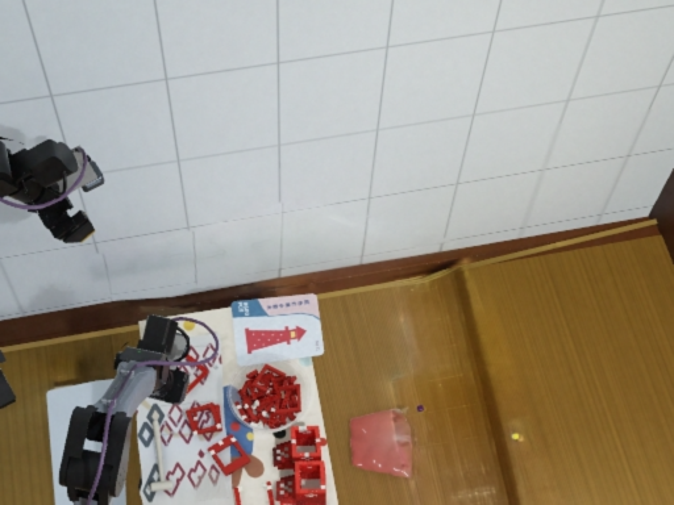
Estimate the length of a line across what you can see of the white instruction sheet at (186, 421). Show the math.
True size ≈ 17.7 cm
Edges: (137, 426), (224, 418)
Size in the image = sqrt((224 - 137)^2 + (426 - 418)^2) = 87 px
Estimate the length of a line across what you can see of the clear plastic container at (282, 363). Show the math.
True size ≈ 16.6 cm
Edges: (228, 393), (310, 393)
Size in the image = 310 - 228 = 82 px
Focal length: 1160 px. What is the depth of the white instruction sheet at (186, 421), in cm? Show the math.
Depth = focal length * true size / size in the image = 1160 * 17.7 / 87 = 236.0 cm
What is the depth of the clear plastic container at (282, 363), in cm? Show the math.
Depth = focal length * true size / size in the image = 1160 * 16.6 / 82 = 234.8 cm
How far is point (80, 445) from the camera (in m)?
1.771
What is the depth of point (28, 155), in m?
1.901
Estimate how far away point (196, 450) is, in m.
2.320
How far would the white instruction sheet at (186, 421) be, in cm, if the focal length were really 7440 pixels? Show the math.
Depth = focal length * true size / size in the image = 7440 * 17.7 / 87 = 1513.7 cm
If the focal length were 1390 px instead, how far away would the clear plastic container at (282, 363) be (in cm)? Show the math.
Depth = focal length * true size / size in the image = 1390 * 16.6 / 82 = 281.4 cm
